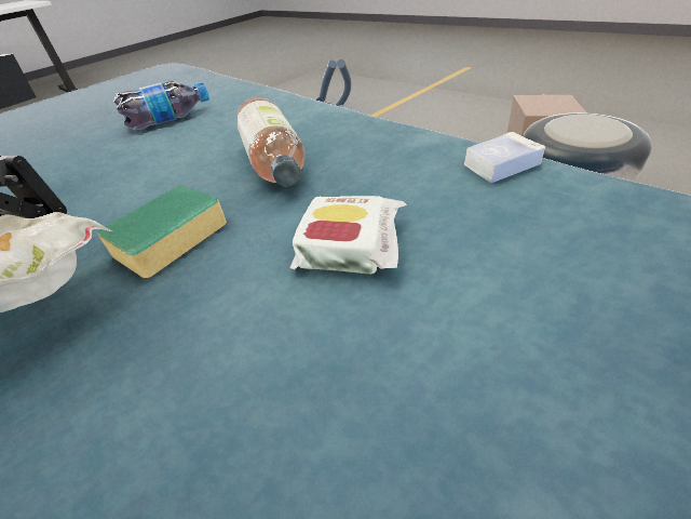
From where the picture was taken, the drink bottle near <152, 100> is about 0.636 m away.
Given the white snack packet near <329, 231> and the surface at <136, 118>, the farther one from the lens is the surface at <136, 118>.
The surface at <38, 258> has a depth from the camera of 0.285 m.
The camera sees the surface at <86, 342> at a depth of 0.308 m.
In this image, the depth of the surface at <629, 433> is roughly 0.214 m.
